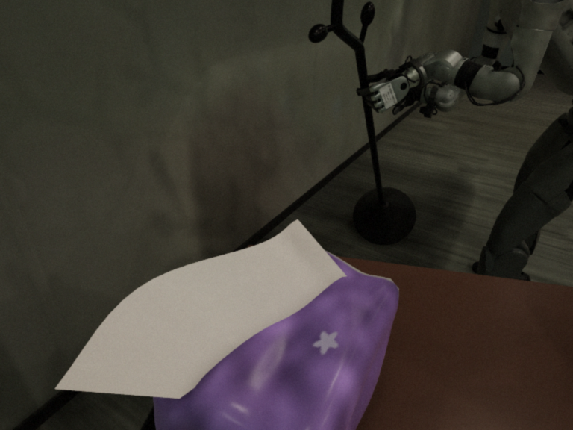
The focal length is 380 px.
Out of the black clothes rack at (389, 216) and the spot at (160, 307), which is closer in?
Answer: the spot at (160, 307)
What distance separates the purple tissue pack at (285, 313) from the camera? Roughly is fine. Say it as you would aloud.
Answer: twenty centimetres
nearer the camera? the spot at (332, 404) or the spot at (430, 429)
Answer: the spot at (332, 404)
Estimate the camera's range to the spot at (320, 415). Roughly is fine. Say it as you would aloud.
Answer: fifteen centimetres
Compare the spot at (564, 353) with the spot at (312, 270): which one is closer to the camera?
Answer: the spot at (312, 270)
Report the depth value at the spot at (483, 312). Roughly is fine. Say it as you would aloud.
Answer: thirty-two centimetres
